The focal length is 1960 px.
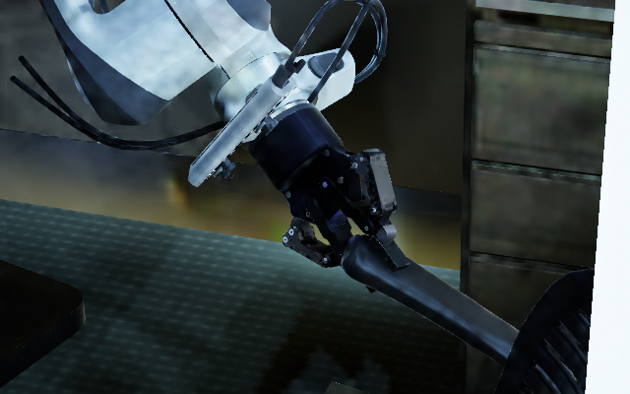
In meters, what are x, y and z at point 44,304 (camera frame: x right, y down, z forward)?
(-0.254, 0.101, 1.847)

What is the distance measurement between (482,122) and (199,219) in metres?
0.997

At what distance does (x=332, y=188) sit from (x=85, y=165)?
5.638 ft

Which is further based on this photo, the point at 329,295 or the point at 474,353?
the point at 329,295

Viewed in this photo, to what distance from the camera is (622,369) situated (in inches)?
11.01

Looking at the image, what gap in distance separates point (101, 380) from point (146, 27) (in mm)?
1390

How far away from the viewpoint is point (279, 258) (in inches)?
131.48

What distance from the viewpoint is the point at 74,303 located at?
184.7 centimetres

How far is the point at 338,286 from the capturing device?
3.258 meters

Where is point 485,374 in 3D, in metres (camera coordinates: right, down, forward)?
(0.237, 0.246, 2.719)

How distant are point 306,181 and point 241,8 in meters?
0.177

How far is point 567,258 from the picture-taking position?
2.583 m

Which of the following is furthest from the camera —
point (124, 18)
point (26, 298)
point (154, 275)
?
point (154, 275)

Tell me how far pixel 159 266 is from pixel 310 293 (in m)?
0.273

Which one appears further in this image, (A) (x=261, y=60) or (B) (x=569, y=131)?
(B) (x=569, y=131)

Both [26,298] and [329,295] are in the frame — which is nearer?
[26,298]

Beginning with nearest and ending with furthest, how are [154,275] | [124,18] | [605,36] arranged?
[124,18]
[605,36]
[154,275]

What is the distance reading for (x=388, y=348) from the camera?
3.095m

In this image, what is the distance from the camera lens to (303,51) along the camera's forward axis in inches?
125.72

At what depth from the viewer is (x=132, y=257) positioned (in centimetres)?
335.5

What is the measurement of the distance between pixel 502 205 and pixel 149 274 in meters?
0.908

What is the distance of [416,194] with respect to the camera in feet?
10.649

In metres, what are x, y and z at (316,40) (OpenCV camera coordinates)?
(0.002, -0.252, 3.175)
